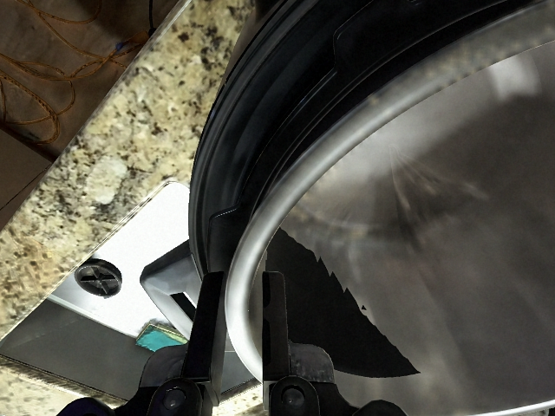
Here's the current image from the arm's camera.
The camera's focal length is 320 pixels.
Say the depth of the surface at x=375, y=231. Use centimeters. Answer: 26.3
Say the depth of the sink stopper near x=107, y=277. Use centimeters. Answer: 59.9
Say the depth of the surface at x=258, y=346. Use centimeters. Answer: 12.4
